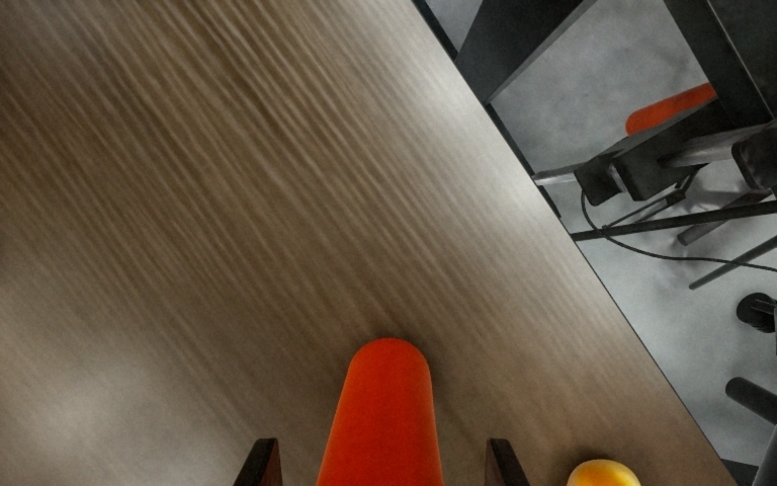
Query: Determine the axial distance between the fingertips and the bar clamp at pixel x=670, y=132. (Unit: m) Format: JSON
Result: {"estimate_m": 0.060}
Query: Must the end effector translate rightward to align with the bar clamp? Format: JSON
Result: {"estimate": true}
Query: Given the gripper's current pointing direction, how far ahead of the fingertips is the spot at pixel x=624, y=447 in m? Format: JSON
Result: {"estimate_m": 0.049}
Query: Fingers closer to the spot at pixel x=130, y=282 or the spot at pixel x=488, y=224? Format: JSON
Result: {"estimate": "spot at pixel x=488, y=224"}
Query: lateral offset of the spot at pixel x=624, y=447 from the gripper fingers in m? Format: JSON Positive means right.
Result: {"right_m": 0.104}
